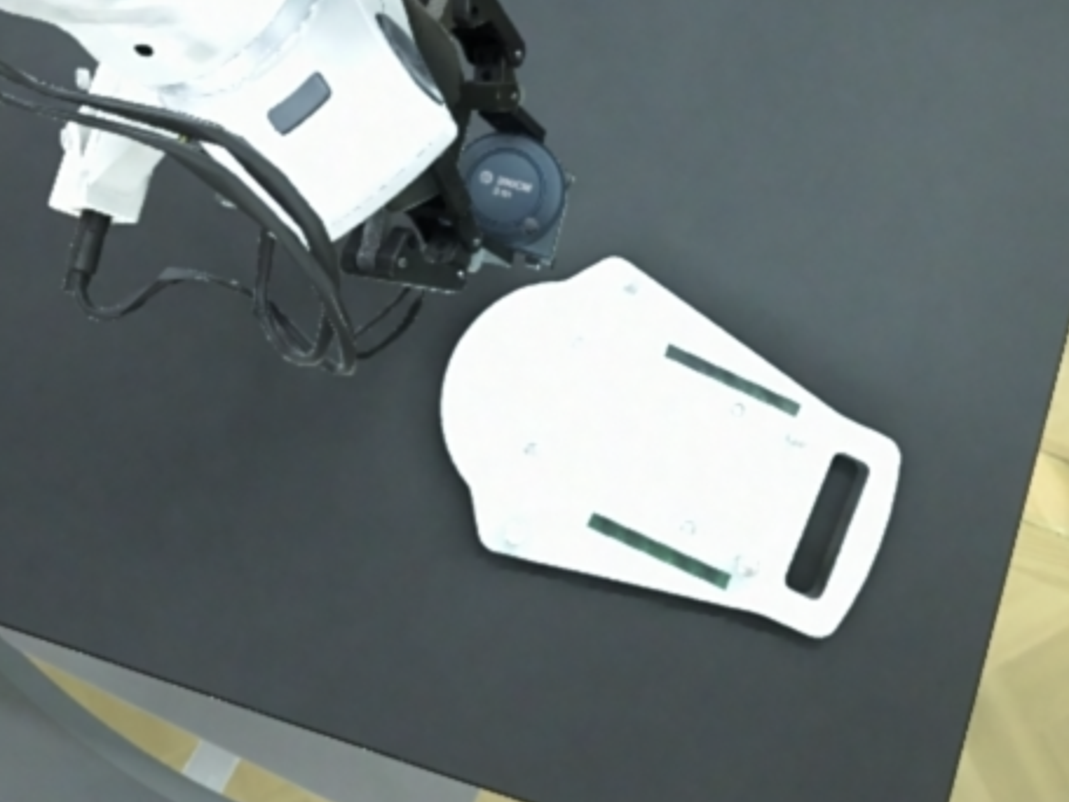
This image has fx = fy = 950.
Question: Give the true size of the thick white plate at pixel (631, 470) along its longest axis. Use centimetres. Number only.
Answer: 28.1

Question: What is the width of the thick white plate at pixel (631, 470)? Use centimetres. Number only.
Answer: 16.4

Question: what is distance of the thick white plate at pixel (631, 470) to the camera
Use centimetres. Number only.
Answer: 57.1

